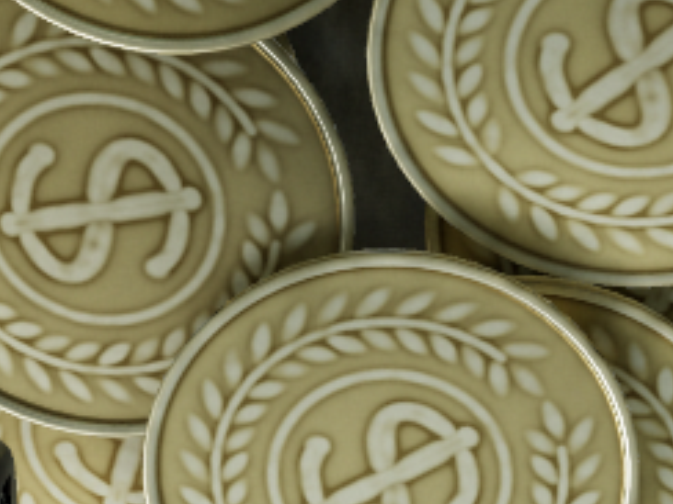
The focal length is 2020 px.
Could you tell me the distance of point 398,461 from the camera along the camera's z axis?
0.140 m

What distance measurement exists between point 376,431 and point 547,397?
0.039ft

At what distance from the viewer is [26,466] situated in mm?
150

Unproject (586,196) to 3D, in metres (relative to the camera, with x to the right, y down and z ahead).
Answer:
(0.016, -0.004, 0.133)

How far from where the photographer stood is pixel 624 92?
0.421 ft

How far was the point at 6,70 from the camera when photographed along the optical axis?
0.132 meters

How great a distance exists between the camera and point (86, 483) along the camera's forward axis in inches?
5.90

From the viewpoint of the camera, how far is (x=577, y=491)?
0.140 m

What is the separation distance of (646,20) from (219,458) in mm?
42

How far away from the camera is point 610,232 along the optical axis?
0.135m

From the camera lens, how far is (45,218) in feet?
0.447

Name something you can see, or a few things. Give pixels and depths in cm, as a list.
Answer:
- gold coin [475, 450]: 13.9 cm

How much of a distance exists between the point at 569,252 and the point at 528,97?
0.012 meters

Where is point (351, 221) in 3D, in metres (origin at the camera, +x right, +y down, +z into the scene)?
(0.001, -0.002, 0.134)
